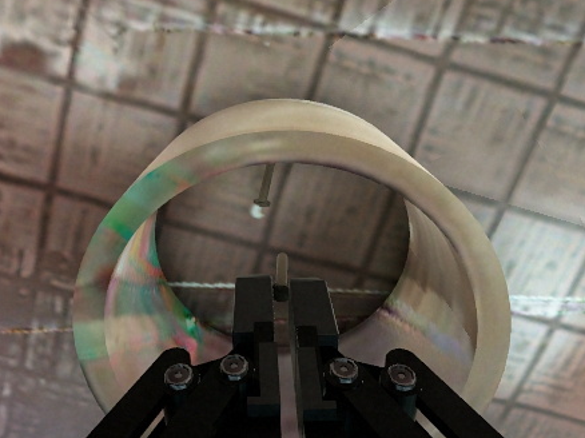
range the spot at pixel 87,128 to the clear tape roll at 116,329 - 2.4 inches
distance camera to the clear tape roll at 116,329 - 4.6 inches
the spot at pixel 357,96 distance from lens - 5.8 inches
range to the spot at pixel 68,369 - 6.7 inches
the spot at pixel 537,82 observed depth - 5.9 inches
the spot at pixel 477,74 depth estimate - 5.8 inches
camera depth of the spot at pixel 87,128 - 5.6 inches
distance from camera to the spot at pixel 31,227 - 6.0 inches
